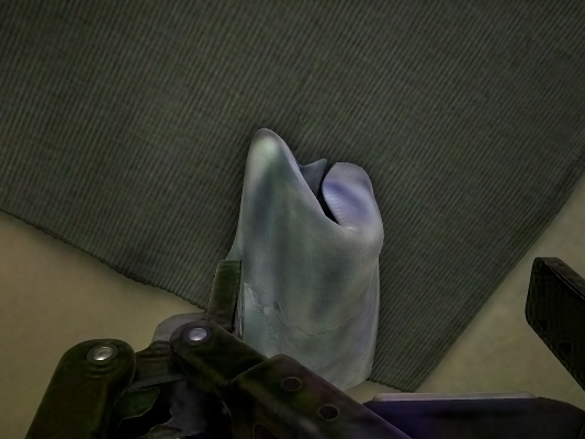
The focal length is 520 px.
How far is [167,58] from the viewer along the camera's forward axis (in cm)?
28.3

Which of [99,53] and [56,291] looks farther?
[56,291]

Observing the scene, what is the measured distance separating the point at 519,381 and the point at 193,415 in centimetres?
33.4

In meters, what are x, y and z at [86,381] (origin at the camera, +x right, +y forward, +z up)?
(-0.038, 0.096, -0.030)

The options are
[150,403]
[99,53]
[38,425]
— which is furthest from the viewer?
[99,53]

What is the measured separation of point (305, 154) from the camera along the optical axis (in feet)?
1.006

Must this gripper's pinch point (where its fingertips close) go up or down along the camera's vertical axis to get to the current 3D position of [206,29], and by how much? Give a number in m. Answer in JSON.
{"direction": "up", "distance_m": 0.117}

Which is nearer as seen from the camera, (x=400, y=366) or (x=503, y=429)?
(x=503, y=429)

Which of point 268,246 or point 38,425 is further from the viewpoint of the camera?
point 268,246

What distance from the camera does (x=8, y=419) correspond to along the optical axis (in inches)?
14.42

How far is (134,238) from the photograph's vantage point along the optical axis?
0.310 metres

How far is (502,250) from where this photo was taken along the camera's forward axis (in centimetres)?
33.6

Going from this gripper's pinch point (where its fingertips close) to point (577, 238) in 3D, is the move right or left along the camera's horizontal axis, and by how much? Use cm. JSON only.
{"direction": "right", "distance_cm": 15.6}

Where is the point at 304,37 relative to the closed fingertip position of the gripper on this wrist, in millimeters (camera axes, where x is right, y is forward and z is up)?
(-22, 113, 114)

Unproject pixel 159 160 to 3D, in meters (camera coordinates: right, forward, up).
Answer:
(-0.076, 0.299, 0.033)

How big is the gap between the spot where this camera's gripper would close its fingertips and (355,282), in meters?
0.100

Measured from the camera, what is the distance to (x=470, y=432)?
0.087 metres

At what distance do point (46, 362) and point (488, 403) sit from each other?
33.2cm

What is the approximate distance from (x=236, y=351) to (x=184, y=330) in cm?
1.4

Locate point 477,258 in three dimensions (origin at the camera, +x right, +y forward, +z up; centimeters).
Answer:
(11.9, 33.8, -2.5)

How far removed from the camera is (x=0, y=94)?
28.5cm

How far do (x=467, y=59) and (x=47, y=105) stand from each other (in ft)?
0.767

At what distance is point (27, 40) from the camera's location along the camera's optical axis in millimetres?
276

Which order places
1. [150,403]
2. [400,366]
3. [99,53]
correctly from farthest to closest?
[400,366], [99,53], [150,403]

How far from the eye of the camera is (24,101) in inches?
11.30

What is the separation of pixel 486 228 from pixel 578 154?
6.9 cm

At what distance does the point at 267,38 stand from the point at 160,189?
104 millimetres
